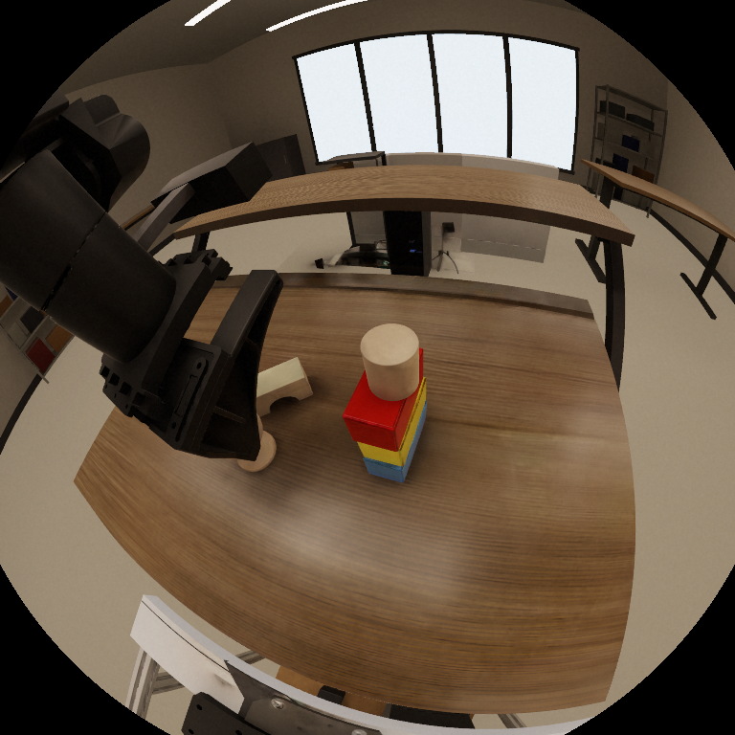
(1) Can you estimate how far the cream wooden block at [277, 378] is from point [434, 421]? Use cm.
Solution: 14.9 cm
(2) Can you estimate how far the blue block at [375, 469] is from the yellow block at [399, 456]? Use cm.
Solution: 4.0 cm
(3) Can you estimate how far point [116, 258] is from the red block at [388, 434]? Use cm.
Solution: 15.8 cm
(4) Can you estimate how far point [320, 212] is from point [347, 353]? Use cm.
Solution: 16.5 cm
(5) Can you estimate how far point [411, 385] is from point [412, 298]? Use cm.
Solution: 23.2 cm
